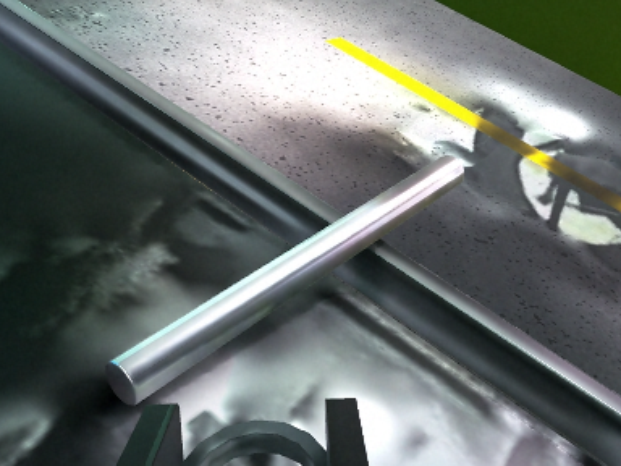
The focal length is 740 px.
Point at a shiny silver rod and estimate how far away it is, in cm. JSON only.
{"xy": [177, 353], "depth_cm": 22.2}
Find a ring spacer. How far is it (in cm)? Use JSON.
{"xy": [304, 455], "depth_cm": 16.0}
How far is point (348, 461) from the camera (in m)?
0.128
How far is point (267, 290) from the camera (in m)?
0.248
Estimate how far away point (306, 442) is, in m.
0.160
